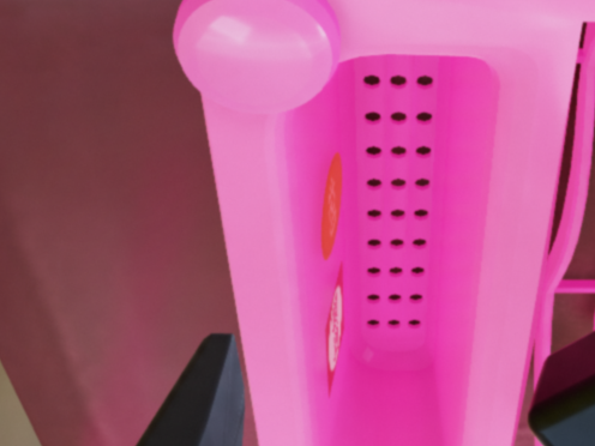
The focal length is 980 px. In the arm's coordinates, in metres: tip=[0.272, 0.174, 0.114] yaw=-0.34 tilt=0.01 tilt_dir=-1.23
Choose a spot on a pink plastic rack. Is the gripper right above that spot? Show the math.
Pink plastic rack: at (257, 66)
Going straight down, the gripper lands at: (429, 15)
Error right in the image ~ -0.030 m
Error up in the image ~ -0.005 m
Image right, in the arm's axes = (cos(yaw), sin(yaw)) = (cos(-0.34), sin(-0.34)) = (0.943, -0.333)
Image up, in the arm's axes = (-sin(yaw), cos(yaw)) = (0.333, 0.943)
Move = error right * image right + error up * image up = -0.030 * (0.943, -0.333) + (-0.005) * (0.333, 0.943) = (-0.030, 0.005) m
Goal = tip + move = (0.272, 0.174) + (-0.030, 0.005) = (0.242, 0.179) m
Length of the move = sqrt((-0.030)**2 + 0.005**2) = 0.030 m
Lined up (within 0.02 m)? 0.030 >= 0.02, so no
